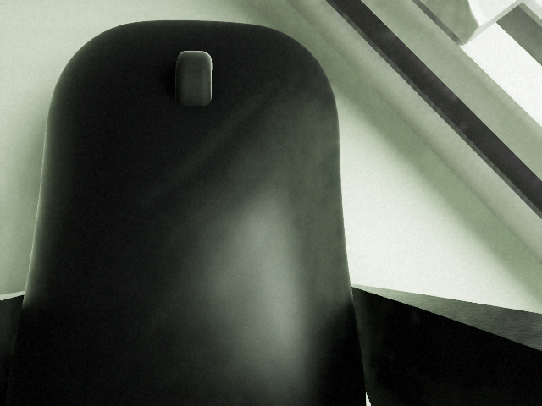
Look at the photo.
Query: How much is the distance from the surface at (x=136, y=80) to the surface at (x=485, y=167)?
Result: 9.8 cm
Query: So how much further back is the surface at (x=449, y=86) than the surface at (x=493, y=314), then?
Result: 6.7 cm
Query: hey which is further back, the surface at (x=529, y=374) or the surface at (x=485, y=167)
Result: the surface at (x=485, y=167)
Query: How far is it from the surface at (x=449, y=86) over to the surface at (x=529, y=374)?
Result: 10.1 cm
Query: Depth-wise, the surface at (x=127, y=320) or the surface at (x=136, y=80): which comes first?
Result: the surface at (x=127, y=320)
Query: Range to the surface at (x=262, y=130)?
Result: 10.2 cm
